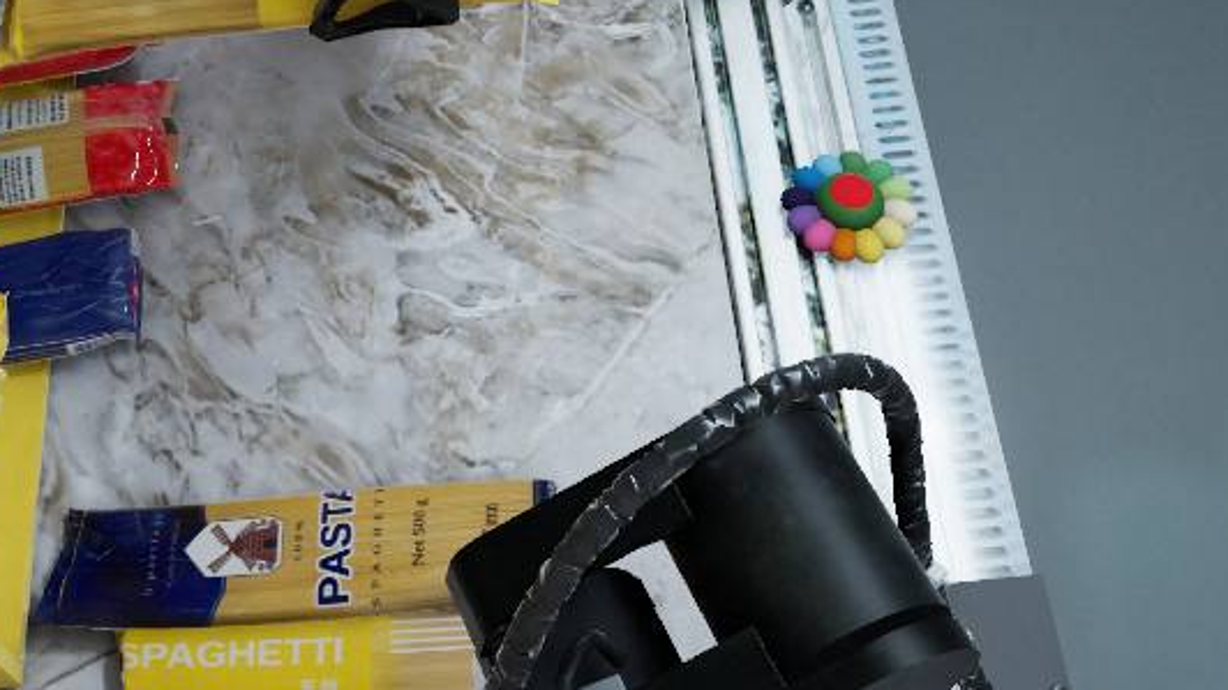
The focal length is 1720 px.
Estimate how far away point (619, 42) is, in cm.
109.2
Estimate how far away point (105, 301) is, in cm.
98.4
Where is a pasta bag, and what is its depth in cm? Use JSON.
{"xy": [261, 564], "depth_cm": 89.9}
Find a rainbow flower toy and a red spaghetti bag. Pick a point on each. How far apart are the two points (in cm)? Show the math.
Rainbow flower toy: pixel (875, 220), depth ≈ 98.6 cm
Red spaghetti bag: pixel (84, 158), depth ≈ 104.6 cm
Gap across the image ≈ 46.9 cm
Depth gap = 104.6 − 98.6 = 6.0 cm
Distance = √(gap across the image² + depth gap²) = √(46.9² + 6.0²) = 47.3 cm
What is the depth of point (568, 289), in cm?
100.2
